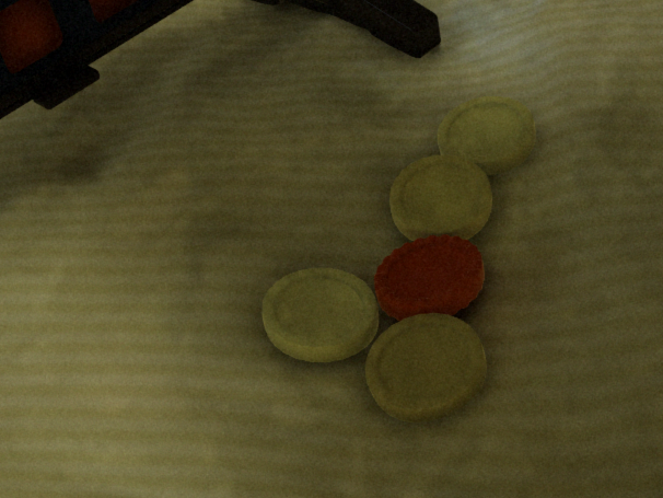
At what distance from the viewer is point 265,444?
0.27 metres

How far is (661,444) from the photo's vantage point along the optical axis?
0.25m

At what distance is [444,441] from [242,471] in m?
0.05

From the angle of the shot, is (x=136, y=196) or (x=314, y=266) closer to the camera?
(x=314, y=266)

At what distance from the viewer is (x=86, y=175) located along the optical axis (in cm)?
36.9

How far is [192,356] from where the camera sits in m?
0.30

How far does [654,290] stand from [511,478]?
0.221ft

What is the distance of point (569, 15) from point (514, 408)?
175mm

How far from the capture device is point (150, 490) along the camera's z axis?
25.6 centimetres

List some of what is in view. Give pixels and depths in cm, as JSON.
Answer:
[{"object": "red-orange chip", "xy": [452, 276], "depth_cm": 29.8}, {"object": "yellow chip", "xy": [452, 367], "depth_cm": 27.6}]

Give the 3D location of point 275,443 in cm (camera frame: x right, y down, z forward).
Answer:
(-1.5, 5.1, 27.2)

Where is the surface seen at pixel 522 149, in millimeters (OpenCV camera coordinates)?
(61, -32, 333)

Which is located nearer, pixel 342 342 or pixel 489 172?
pixel 342 342

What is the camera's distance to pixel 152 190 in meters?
0.35

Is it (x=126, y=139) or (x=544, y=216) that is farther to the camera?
(x=126, y=139)

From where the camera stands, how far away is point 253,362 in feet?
0.97

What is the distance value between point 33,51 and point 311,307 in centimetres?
13.1

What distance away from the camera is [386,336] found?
0.29m
